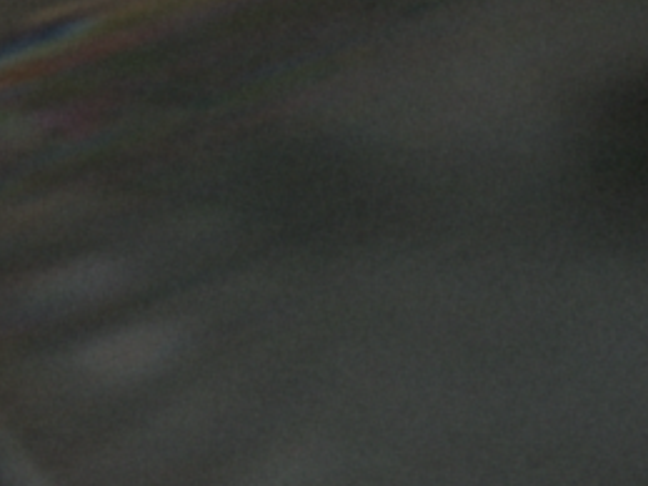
the spot at <346, 384> z-depth: 68.4 cm
the spot at <118, 422> distance to camera: 67.5 cm
the spot at <384, 149> depth (from camera): 71.7 cm
the spot at <316, 164>–the spot at <534, 341> distance: 4.5 cm
